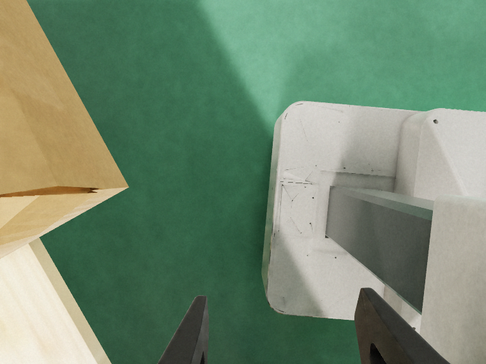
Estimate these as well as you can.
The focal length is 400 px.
[INFO] closest to end effector among pixel (69, 129) and pixel (431, 291): Pixel (69, 129).
[INFO] pixel (5, 114) side relative to gripper (left/right): Left.
[INFO] remaining stroke from the jaw tips to pixel (5, 114): 5 in.
